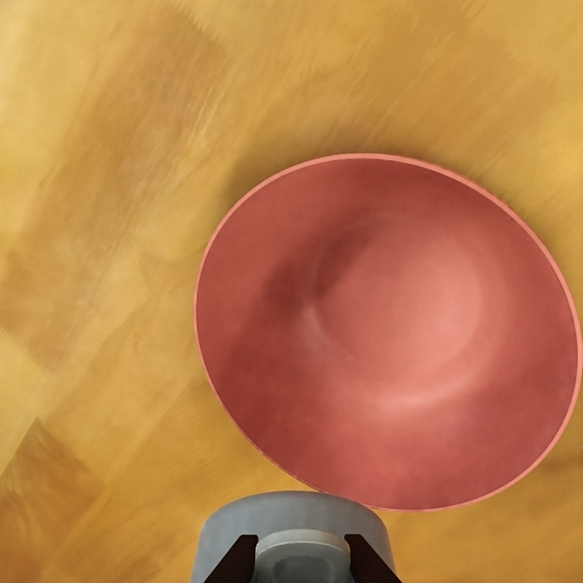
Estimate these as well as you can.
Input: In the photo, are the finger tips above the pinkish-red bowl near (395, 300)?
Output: No.
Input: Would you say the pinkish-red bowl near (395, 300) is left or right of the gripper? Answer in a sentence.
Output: In the photo, the pinkish-red bowl near (395, 300) is found to the right of the gripper.
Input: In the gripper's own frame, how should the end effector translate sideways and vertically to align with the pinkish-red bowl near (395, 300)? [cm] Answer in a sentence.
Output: Aligning the claw with the pinkish-red bowl near (395, 300) in the gripper's own frame takes 5.1 cm right and 2.2 cm down.
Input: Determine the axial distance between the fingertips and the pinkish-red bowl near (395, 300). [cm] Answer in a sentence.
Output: Along the gripper's pointing direction, the pinkish-red bowl near (395, 300) lies ahead of the fingertips by 18.4 cm.
